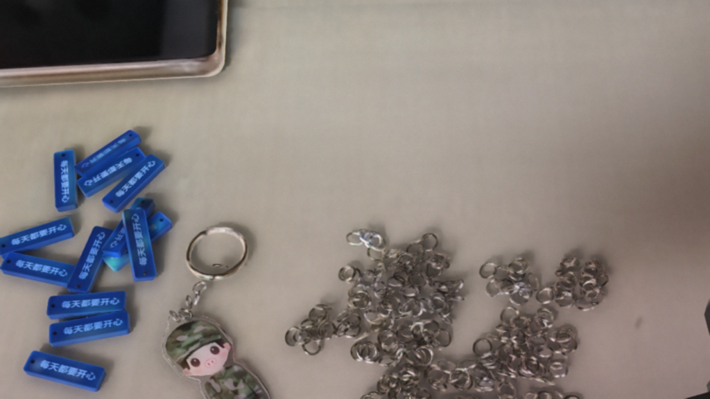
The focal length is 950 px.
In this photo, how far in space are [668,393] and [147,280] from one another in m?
0.20

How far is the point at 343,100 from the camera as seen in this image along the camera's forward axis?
41.9cm

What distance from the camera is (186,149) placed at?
407 millimetres

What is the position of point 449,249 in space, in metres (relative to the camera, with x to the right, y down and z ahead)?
(0.037, 0.020, 0.373)

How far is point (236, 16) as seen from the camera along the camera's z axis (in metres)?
0.45

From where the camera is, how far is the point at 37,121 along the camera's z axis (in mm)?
419

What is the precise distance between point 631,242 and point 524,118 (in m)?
0.07

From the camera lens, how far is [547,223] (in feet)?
1.24

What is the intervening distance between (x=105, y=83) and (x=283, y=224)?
0.12 m

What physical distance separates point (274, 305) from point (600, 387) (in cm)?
12.4

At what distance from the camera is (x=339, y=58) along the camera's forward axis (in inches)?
17.06

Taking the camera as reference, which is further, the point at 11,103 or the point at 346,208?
the point at 11,103

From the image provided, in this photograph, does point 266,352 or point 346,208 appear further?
point 346,208

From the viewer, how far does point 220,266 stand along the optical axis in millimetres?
366

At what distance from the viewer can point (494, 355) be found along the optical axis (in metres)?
0.34

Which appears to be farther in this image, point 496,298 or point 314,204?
point 314,204

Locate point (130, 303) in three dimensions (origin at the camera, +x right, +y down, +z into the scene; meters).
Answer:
(-0.087, 0.040, 0.365)
